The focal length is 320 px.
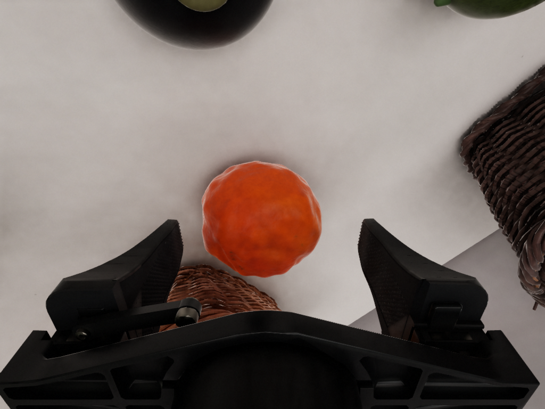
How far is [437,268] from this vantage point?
0.400ft

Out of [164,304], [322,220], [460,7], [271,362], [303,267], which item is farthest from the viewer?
[303,267]

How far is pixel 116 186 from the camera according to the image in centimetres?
19.6

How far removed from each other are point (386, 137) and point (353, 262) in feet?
0.479

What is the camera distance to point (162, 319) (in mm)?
103

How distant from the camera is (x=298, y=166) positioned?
0.733ft

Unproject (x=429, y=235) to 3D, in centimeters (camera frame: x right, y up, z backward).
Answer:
(16.2, -3.2, -33.1)

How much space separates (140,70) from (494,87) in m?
0.229

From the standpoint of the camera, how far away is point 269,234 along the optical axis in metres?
0.171

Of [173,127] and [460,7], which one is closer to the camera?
[460,7]

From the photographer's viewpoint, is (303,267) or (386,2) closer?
(386,2)

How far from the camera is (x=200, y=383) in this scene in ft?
0.272

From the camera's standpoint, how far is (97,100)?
0.527 ft

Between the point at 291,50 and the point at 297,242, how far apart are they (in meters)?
0.103

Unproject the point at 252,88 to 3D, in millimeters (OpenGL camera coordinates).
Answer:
(-11, 64, -177)

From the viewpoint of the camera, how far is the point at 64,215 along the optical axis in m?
0.200

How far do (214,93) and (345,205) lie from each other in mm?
142
